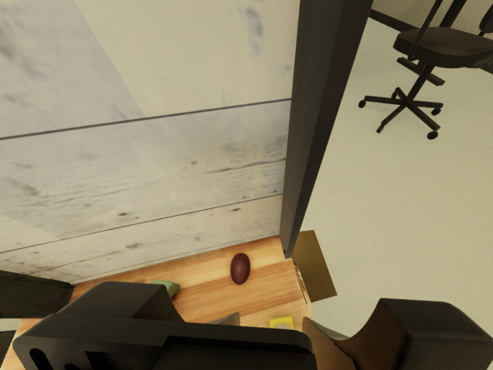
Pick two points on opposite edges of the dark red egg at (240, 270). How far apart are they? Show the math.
Actual size ~ 4.8 cm
Edge pixels: (240, 252), (240, 284)
Size in the image = 284 - 252 = 32 px
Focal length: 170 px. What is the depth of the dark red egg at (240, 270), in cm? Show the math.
Depth = focal length * actual size / size in the image = 170 * 4.8 / 32 = 25.5 cm
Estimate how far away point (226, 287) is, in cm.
26.5
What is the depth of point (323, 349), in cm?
8.8
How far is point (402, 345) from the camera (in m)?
0.039
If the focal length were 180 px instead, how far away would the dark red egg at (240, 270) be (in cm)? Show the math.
Depth = focal length * actual size / size in the image = 180 * 4.8 / 32 = 27.0 cm
